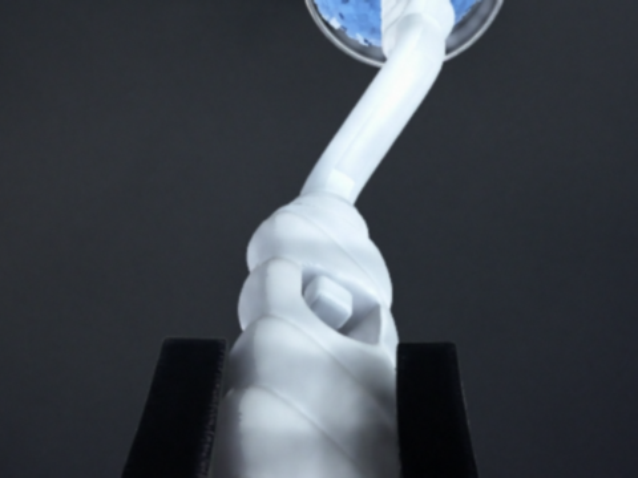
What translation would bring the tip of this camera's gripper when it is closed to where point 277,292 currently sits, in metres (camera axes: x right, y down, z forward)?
(-0.004, -0.013, 0.005)

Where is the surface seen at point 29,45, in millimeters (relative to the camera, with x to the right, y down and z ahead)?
(-184, -123, 642)

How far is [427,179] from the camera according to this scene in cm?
67.5

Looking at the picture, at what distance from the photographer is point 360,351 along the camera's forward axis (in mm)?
118

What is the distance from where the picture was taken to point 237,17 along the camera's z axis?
63.0 cm

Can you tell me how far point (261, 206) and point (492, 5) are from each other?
1.048 feet

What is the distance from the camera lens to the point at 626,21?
24.56 inches

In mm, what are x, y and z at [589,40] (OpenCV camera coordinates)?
(172, -126, 630)

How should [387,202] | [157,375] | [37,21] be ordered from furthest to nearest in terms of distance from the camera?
[387,202], [37,21], [157,375]

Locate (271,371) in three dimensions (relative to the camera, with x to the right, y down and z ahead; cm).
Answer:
(-0.5, 1.4, 10.7)

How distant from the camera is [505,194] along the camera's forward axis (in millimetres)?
678

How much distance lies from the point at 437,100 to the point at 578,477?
0.334m

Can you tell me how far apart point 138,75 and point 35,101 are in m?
0.072

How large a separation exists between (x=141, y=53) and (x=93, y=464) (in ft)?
1.098

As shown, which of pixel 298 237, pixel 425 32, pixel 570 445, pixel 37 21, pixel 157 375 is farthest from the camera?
pixel 570 445

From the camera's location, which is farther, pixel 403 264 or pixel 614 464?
pixel 614 464

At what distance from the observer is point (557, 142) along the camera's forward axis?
660 millimetres

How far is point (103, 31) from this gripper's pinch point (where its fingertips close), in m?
0.559

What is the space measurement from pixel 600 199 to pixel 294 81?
8.79 inches

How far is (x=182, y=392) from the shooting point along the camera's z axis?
0.101 metres

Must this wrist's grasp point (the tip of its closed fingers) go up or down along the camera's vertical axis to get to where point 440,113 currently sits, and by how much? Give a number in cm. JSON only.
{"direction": "up", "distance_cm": 10.2}

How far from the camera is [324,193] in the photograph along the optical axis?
155 mm

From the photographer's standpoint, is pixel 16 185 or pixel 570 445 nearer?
pixel 16 185

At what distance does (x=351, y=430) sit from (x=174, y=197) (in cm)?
59.2

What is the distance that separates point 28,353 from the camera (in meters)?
0.744

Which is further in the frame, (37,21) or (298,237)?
(37,21)

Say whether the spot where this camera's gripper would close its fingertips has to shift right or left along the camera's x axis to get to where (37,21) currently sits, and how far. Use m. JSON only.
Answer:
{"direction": "left", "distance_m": 0.176}
